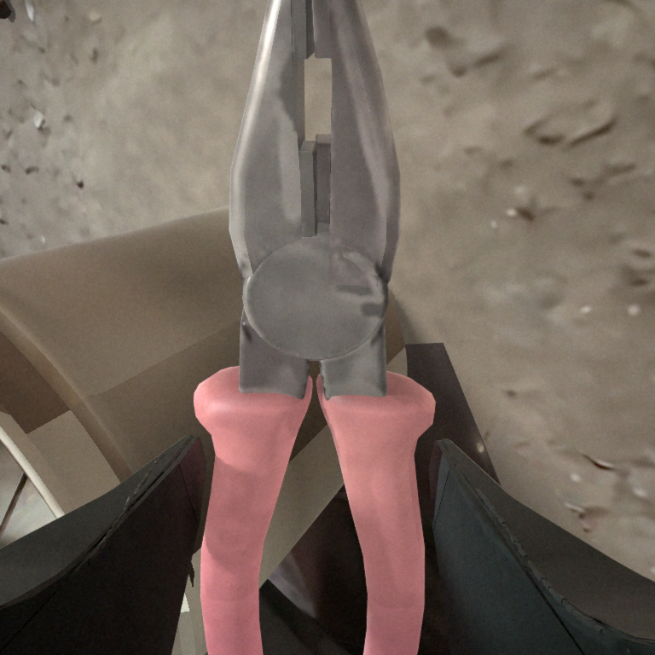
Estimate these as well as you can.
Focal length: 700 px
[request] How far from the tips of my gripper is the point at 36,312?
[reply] The fingertips are 19.3cm from the point at 36,312.
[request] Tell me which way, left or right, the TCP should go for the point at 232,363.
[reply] Confirmed: left.
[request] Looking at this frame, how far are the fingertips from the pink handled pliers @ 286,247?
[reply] roughly 4.5cm
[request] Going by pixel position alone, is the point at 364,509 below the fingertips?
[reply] Yes.
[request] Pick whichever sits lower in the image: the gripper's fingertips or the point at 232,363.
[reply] In the image, the gripper's fingertips appear lower than the point at 232,363.
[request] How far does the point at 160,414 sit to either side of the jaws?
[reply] For the point at 160,414: 7.0cm to the left.
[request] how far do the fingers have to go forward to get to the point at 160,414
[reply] Looks like 8.9cm.
